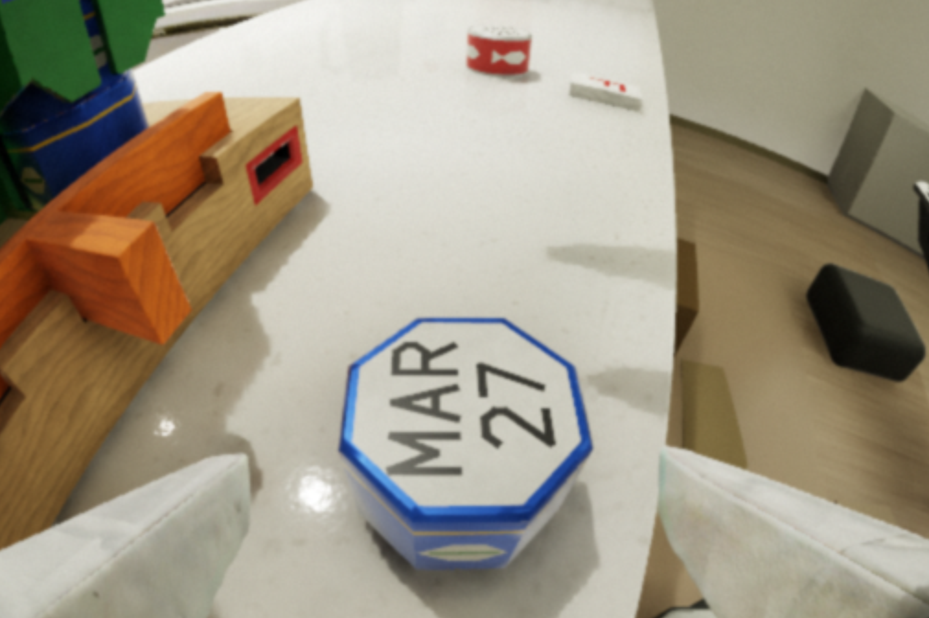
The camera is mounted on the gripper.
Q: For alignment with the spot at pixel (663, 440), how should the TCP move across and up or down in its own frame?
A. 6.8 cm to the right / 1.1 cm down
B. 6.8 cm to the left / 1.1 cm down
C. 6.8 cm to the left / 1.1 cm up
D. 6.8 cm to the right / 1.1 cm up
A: A
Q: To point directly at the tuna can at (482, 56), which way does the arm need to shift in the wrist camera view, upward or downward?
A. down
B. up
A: B
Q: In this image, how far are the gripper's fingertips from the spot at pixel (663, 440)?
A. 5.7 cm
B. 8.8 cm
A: B
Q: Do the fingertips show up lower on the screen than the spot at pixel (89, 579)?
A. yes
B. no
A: B
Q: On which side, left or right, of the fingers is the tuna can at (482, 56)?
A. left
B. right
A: B
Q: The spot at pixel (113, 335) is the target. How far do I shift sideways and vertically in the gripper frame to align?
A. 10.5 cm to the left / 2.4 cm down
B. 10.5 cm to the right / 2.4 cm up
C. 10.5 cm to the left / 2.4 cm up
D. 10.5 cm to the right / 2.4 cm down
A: C
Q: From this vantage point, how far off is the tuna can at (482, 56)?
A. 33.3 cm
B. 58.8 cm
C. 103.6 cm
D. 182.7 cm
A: A
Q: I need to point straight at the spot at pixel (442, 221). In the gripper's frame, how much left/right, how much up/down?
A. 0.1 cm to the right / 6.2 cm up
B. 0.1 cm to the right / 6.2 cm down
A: A
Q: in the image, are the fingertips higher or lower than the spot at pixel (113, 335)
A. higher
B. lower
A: B
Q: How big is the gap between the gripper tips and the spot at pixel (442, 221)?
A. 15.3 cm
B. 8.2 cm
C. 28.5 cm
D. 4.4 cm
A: A
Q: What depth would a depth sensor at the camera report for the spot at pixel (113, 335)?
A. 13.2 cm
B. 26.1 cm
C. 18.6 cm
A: A
